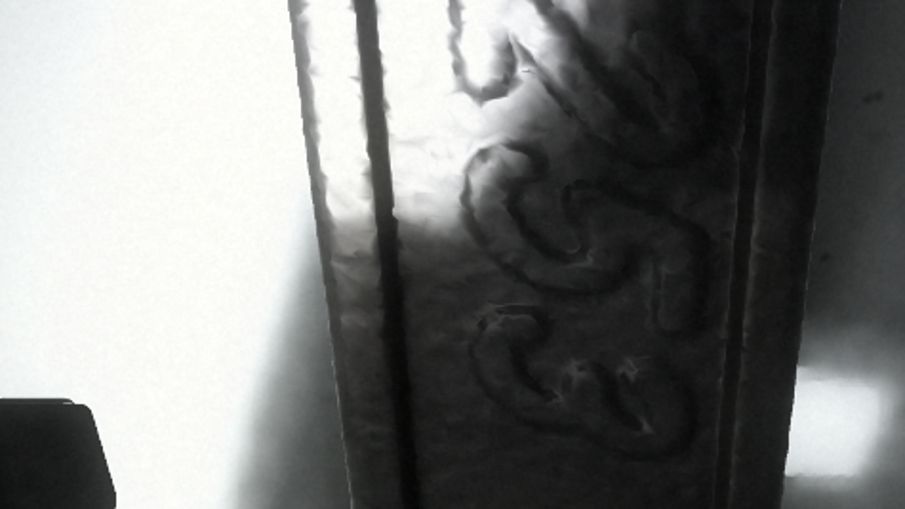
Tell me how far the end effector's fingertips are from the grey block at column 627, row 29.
38 millimetres
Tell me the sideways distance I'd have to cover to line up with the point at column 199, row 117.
left by 44 millimetres
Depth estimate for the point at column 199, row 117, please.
159 millimetres
